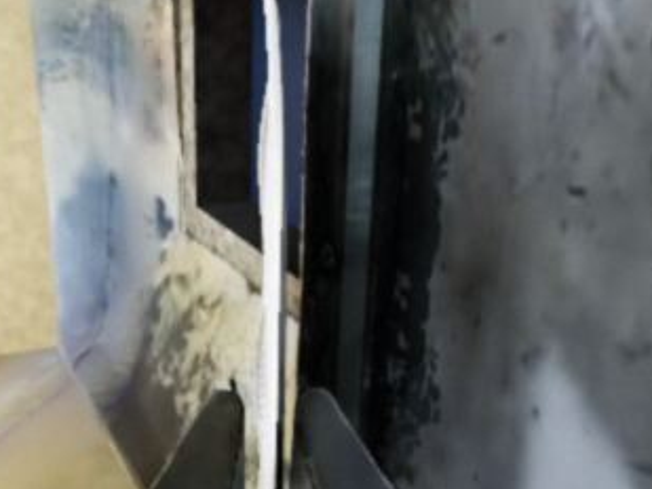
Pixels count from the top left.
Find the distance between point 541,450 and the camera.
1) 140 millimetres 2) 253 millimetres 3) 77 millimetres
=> 1
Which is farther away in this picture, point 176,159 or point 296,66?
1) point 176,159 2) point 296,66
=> 1
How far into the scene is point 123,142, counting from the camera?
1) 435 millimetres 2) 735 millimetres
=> 1
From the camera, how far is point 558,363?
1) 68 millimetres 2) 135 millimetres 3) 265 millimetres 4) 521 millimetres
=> 2
